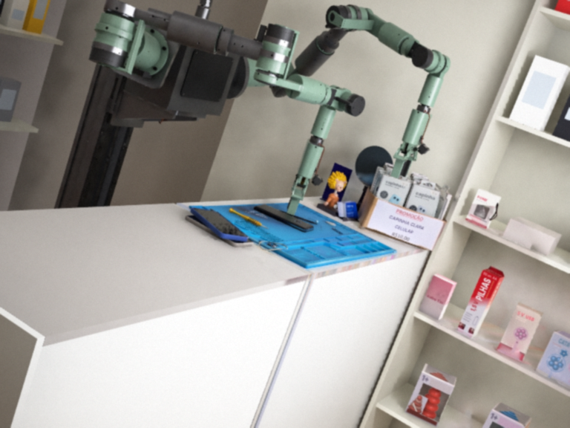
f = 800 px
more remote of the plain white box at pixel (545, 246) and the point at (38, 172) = point at (38, 172)
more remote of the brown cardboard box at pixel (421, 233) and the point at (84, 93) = point at (84, 93)
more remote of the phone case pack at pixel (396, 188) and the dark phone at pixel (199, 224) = phone case pack
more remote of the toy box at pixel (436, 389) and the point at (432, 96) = toy box at pixel (436, 389)
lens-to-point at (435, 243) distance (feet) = 8.0
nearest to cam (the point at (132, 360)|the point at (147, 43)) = point at (132, 360)
